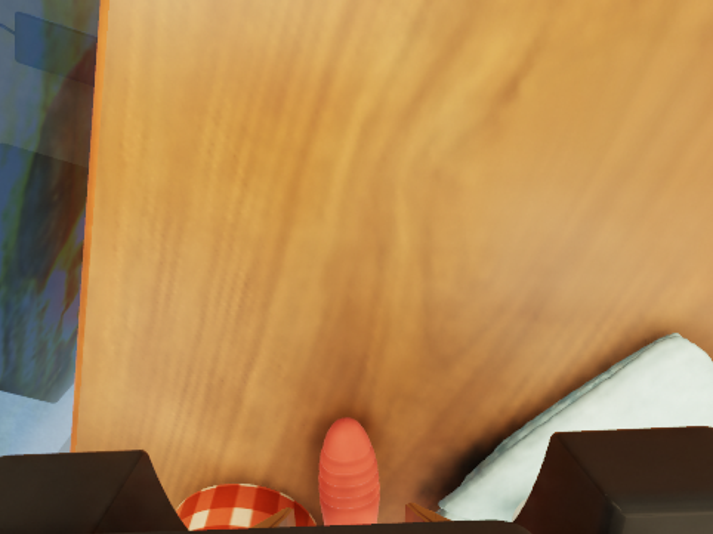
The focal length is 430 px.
Distance of the red-handled spoon from the lens? In centimeters, please.
around 15.0 centimeters

What's the along-axis gap between the gripper tips and the point at <193, 123>? In centimeters, please.
around 1.8 centimeters

Where does the red-handled spoon sit laterally compared with the fingertips? In centimeters, please.
left by 0.2 centimeters

Which way, up or down in the wrist camera picture, should the jaws move so they point straight at the red-handled spoon?
up

Where do I need to move, side to side and up and down, to be pointing at the point at <193, 123>? In centimeters, please.
left by 4.5 centimeters; up by 12.5 centimeters

